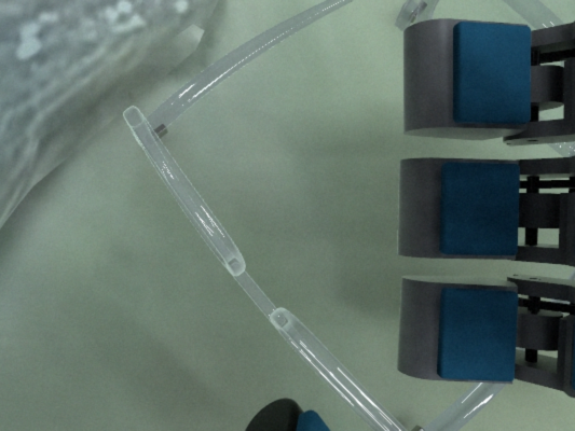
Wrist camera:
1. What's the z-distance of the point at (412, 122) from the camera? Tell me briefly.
Roughly 110 millimeters.
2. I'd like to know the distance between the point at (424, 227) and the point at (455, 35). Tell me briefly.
approx 44 millimeters
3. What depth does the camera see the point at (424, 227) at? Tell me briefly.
About 114 millimeters.
